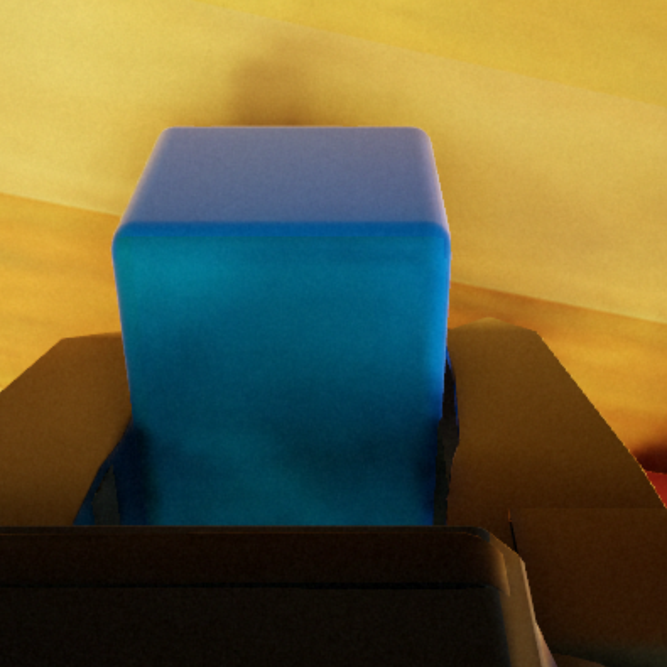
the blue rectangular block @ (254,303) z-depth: 87 millimetres.
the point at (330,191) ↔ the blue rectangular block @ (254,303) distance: 13 millimetres.
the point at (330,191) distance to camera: 91 millimetres.
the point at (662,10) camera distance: 115 millimetres.
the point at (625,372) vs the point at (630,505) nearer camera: The point at (630,505).
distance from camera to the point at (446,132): 123 millimetres.
